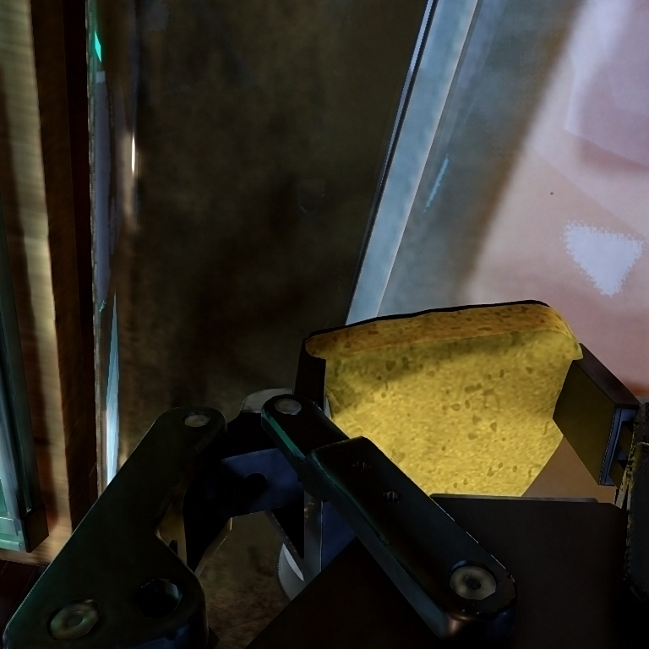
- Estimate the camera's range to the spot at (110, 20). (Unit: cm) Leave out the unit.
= 15
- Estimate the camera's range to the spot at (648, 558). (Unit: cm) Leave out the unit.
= 8
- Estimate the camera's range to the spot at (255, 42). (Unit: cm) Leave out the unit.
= 15
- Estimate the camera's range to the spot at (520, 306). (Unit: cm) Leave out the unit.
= 15
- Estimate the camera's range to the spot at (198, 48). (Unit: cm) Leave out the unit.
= 15
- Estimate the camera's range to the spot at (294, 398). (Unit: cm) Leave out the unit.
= 12
